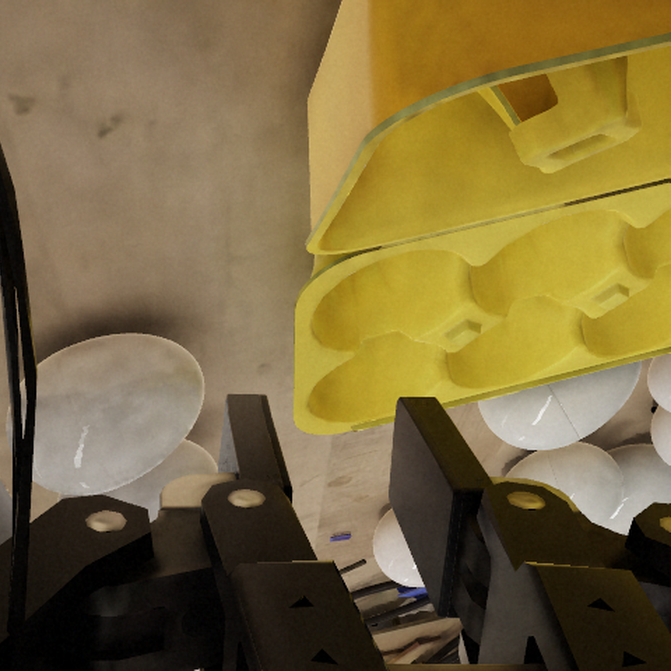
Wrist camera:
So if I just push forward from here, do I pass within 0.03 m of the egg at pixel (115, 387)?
nope
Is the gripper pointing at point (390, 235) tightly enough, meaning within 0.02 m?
nope
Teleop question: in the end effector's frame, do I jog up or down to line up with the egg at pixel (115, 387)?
down
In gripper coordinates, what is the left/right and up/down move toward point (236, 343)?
0.008 m left and 0.031 m down
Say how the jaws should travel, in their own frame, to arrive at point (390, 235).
0.025 m right, 0.023 m up and 0.071 m forward
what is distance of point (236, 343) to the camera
about 0.321 m
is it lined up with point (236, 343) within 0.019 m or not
nope
